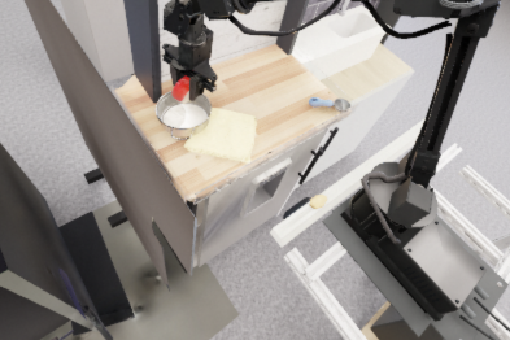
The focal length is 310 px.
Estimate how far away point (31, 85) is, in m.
1.28
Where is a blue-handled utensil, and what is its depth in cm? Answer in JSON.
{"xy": [340, 105], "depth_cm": 67.3}
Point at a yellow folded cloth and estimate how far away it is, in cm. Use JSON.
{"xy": [223, 130], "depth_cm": 56.9}
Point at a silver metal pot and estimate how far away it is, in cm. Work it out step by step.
Position in the image: (184, 120)
Opposite edges: (155, 114), (209, 118)
Size in pixels = sqrt((209 - 155)^2 + (118 - 114)^2) = 54 px
Actual size: about 9.5 cm
Depth = focal length * actual size / size in pixels = 310 * 9.5 / 54 = 54.5 cm
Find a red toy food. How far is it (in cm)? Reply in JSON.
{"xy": [179, 95], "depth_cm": 49.1}
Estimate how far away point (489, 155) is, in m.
1.58
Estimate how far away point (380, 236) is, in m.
0.47
